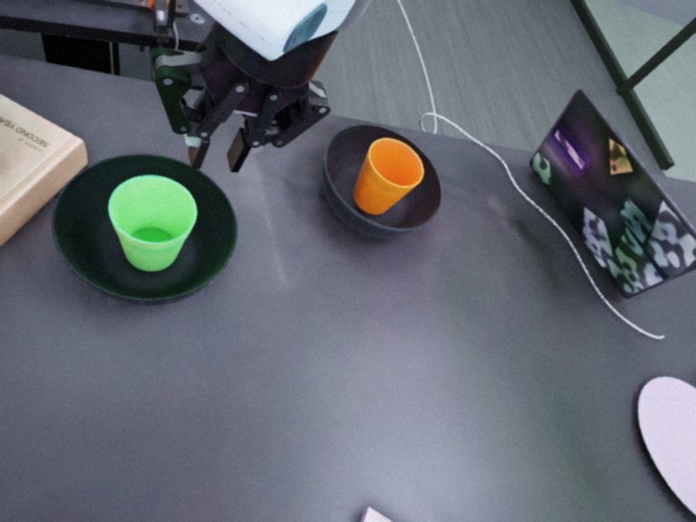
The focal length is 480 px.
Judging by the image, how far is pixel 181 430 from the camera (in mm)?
461

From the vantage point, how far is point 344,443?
513 mm

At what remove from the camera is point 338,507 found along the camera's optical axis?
481 mm

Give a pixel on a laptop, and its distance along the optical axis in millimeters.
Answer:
(608,175), 689 millimeters

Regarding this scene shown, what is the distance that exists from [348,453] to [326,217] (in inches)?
11.73

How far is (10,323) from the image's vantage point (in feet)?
1.474

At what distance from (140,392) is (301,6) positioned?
38.5 centimetres

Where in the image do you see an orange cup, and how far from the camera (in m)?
[397,170], 0.664 m

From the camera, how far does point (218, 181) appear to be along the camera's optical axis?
60.9 centimetres

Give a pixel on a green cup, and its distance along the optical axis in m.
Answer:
[167,219], 0.526 m

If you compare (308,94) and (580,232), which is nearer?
(308,94)

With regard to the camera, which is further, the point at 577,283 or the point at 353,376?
the point at 577,283

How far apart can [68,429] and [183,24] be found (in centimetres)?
54.7

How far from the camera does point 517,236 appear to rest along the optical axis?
771 mm

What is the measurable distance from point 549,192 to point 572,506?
1.646 feet

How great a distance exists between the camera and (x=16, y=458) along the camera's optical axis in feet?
1.328

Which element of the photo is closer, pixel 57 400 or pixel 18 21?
pixel 57 400

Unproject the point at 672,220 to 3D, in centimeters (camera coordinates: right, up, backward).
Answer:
(42.0, 5.2, -61.9)

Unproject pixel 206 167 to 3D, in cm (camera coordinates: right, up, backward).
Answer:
(-18.2, 12.0, -61.2)

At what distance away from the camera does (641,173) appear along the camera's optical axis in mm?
632
